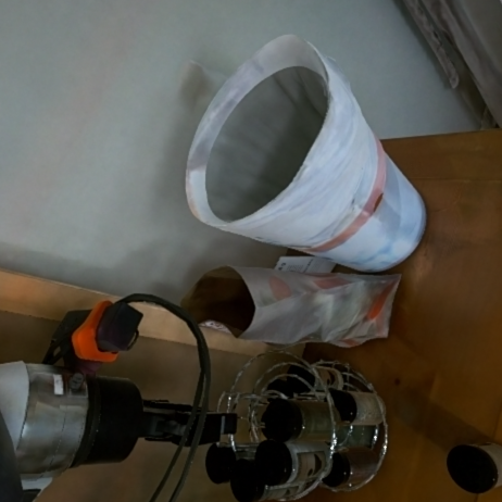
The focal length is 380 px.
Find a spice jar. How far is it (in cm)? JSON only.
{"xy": [316, 418], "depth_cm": 42.5}
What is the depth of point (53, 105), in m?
0.522
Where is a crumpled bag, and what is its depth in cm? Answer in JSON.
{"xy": [245, 290], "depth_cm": 60.6}
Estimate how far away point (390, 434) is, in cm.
55.0
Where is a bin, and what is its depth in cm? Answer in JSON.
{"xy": [315, 164], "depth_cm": 36.9}
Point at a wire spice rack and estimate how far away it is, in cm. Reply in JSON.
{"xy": [367, 435], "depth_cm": 56.2}
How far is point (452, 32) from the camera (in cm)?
94.4
